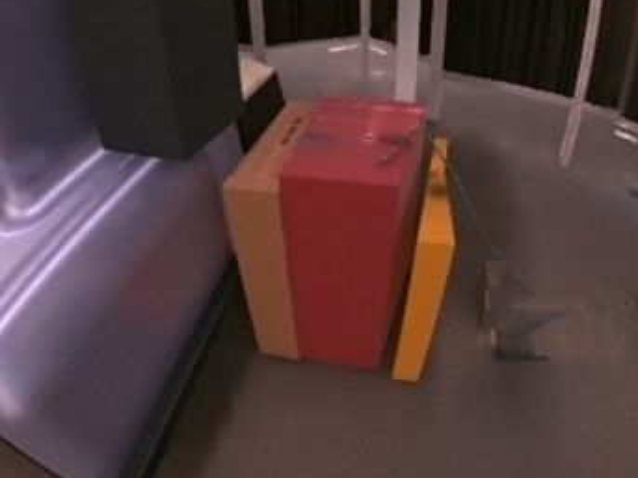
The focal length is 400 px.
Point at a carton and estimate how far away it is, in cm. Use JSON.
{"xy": [250, 199], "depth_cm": 46.4}
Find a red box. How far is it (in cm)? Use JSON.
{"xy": [335, 240], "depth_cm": 47.9}
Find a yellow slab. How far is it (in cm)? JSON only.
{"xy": [432, 248], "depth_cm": 43.5}
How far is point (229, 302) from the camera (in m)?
0.55
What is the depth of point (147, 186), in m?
0.41
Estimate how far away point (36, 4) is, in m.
0.34
